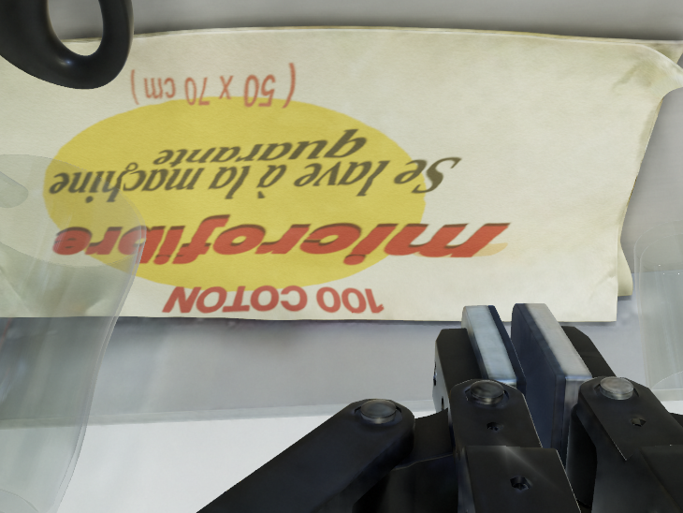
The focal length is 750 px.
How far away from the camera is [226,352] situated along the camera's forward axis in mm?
610

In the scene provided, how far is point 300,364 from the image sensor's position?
58.8 cm

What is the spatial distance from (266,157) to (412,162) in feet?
0.303

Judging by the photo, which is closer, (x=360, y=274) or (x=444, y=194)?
(x=444, y=194)

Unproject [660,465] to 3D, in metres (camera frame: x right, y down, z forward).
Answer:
(0.040, 0.026, 0.093)

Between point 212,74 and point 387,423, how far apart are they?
34.5 cm

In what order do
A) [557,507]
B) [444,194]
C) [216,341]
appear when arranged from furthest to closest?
[216,341]
[444,194]
[557,507]

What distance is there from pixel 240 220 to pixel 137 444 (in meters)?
0.207

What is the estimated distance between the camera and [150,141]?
1.552 feet

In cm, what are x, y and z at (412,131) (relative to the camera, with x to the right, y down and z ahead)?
(4.2, -7.5, 45.1)

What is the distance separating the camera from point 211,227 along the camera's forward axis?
545 mm

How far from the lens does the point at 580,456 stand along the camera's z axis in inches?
4.77

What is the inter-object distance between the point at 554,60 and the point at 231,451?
0.369m

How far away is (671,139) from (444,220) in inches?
5.99

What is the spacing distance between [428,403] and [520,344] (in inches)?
15.97

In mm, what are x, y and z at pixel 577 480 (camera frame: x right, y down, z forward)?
(39, 37, 123)

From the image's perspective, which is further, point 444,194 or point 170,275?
point 170,275

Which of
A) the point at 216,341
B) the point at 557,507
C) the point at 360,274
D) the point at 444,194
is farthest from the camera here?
the point at 216,341

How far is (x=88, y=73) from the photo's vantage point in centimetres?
28.3

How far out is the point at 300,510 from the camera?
95 mm

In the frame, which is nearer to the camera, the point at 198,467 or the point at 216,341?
the point at 198,467

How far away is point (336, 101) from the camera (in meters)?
0.436

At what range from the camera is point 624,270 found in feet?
1.776
